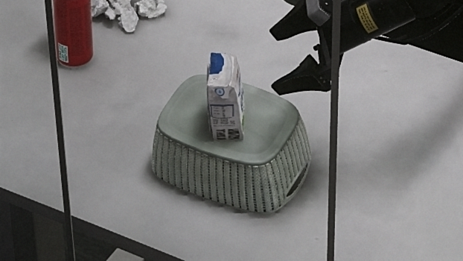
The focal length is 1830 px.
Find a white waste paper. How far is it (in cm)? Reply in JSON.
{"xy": [158, 7], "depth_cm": 288.5}
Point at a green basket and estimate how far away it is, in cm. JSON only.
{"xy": [176, 121], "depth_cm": 253.7}
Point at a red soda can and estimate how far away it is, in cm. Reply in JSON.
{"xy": [76, 33], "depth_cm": 273.7}
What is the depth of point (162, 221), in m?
2.524
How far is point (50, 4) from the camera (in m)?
2.297
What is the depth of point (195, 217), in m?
2.532
